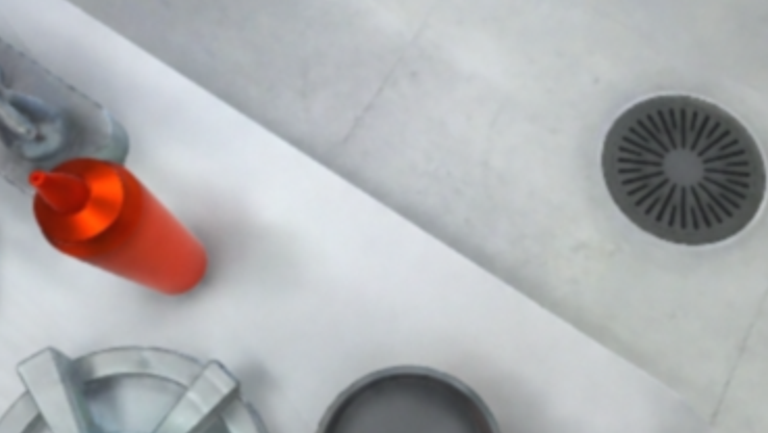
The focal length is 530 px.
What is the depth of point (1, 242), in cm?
26.2
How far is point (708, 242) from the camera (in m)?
0.72
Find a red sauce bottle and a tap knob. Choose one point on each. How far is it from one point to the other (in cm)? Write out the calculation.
Red sauce bottle: at (92, 194), depth ≈ 17.2 cm
Tap knob: at (44, 142), depth ≈ 24.2 cm
Gap in the image plane ≈ 6.9 cm
Depth gap = 24.2 − 17.2 = 7.0 cm
Total distance = √(gap in the image plane² + depth gap²) = √(6.9² + 7.0²) = 9.8 cm
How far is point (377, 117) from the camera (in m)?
0.77
